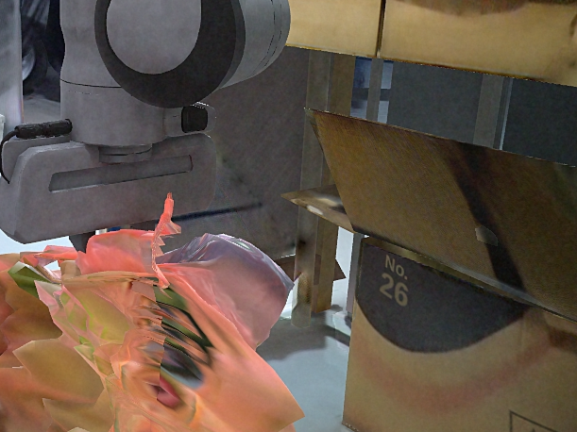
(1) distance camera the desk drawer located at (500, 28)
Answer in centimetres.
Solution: 78.1 cm
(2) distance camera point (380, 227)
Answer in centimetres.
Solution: 116.9 cm
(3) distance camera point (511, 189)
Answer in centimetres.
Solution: 91.6 cm
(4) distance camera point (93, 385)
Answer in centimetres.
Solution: 69.2 cm
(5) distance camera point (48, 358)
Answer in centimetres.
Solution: 70.1 cm
